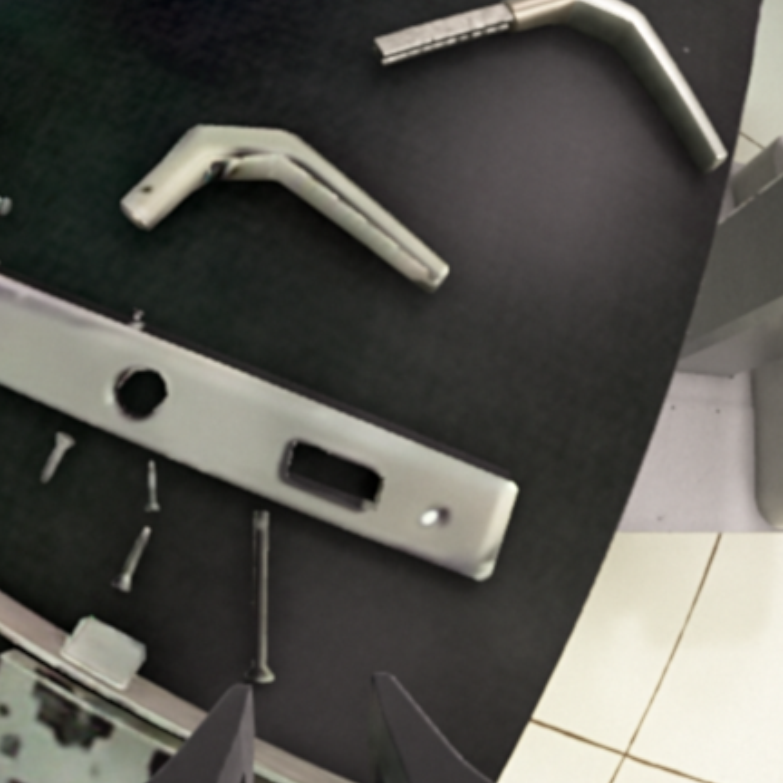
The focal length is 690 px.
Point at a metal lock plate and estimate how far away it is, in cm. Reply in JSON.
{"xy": [432, 484], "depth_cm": 19.1}
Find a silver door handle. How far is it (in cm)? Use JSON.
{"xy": [644, 49], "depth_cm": 20.7}
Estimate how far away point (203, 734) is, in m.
0.08
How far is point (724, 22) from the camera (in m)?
0.23
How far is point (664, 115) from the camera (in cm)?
21.7
